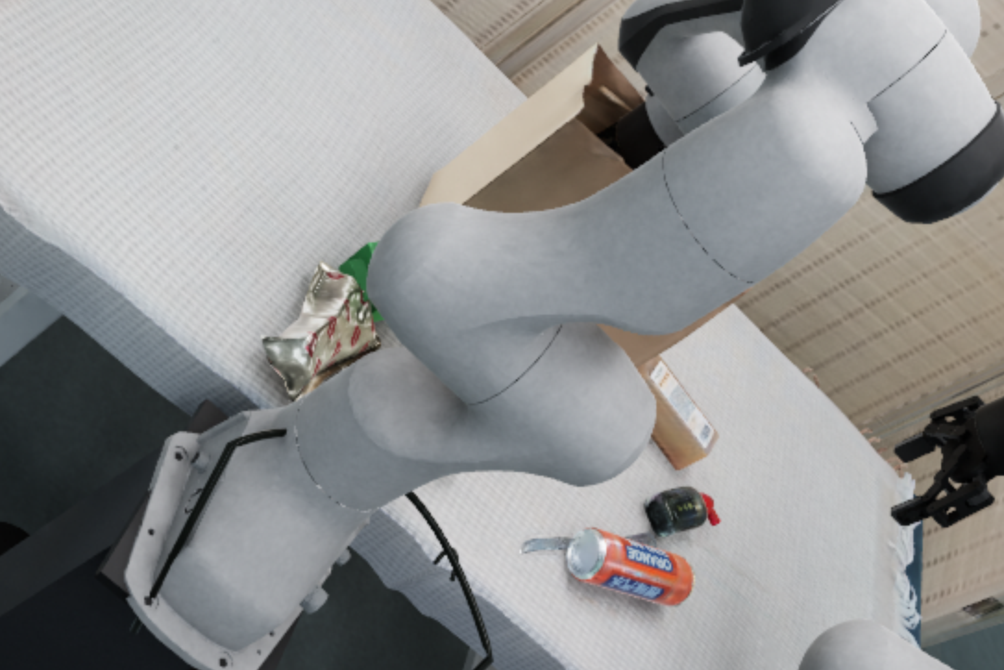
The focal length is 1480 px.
> teleop here, will the orange drink can located at (659, 569) fit between the pads at 0.02 meters open?
a: Yes b: No
b
> how far the orange drink can located at (659, 569) from the black bottle located at (677, 502)
a: 0.03 meters b: 0.06 meters c: 0.02 meters d: 0.13 meters
d
